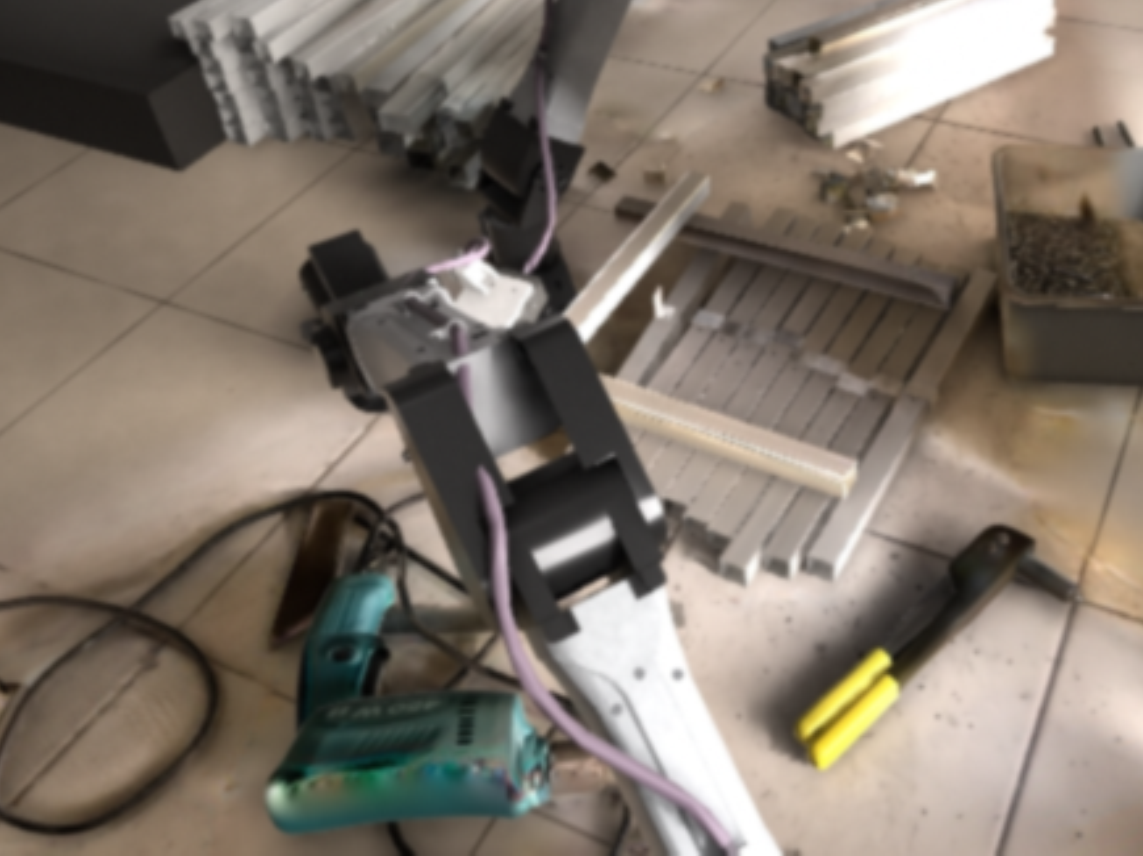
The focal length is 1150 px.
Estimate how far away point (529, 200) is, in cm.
105.7
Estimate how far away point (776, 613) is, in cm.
85.3
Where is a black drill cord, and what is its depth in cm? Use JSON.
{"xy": [503, 678], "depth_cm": 80.8}
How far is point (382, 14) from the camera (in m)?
1.35
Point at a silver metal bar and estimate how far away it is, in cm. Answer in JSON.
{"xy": [742, 557], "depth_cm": 86.2}
